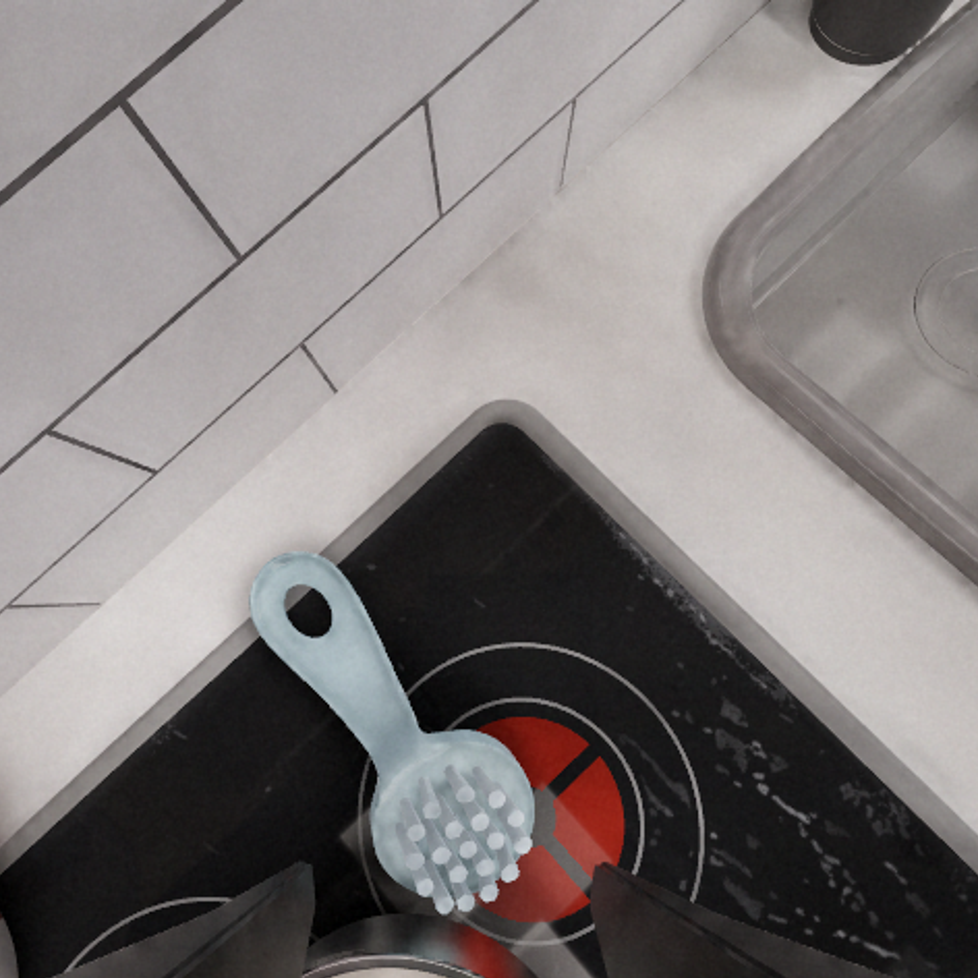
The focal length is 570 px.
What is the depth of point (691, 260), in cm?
18.0
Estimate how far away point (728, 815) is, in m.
0.148
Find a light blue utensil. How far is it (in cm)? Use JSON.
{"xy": [463, 807], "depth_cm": 13.7}
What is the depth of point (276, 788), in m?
0.160
